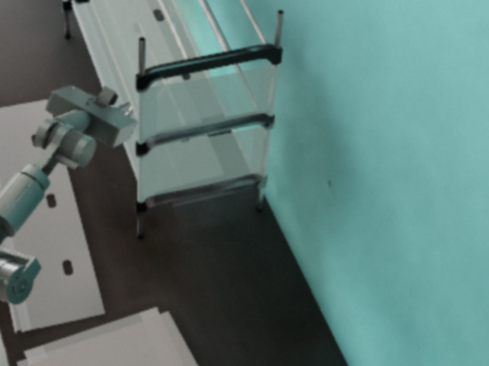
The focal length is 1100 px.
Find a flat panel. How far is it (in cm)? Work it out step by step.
Position in the image: (98, 331)
Edge pixels: (26, 358), (159, 313)
Span in the image = sqrt((159 - 26)^2 + (358 - 313)^2) = 140 px
True span ≈ 27.1 cm
Distance from the camera = focal length * true span / span in the image = 1100 * 27.1 / 140 = 212.9 cm
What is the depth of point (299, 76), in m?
2.09
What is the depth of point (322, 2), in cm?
190.5
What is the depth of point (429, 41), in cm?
156.1
